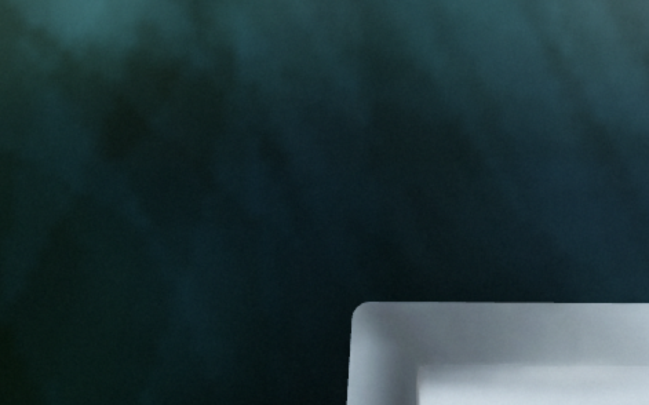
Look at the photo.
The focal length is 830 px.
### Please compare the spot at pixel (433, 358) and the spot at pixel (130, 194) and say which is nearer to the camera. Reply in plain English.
Of the spot at pixel (433, 358) and the spot at pixel (130, 194), the lower depth value goes to the spot at pixel (433, 358).

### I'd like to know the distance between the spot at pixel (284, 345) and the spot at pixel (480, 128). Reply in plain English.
The Euclidean distance from the spot at pixel (284, 345) to the spot at pixel (480, 128) measures 114 mm.

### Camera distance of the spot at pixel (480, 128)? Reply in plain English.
The spot at pixel (480, 128) has a depth from the camera of 328 mm.

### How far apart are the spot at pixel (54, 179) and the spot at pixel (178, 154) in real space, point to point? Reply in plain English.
The direct distance between the spot at pixel (54, 179) and the spot at pixel (178, 154) works out to 48 mm.

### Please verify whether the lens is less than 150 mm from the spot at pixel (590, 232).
no

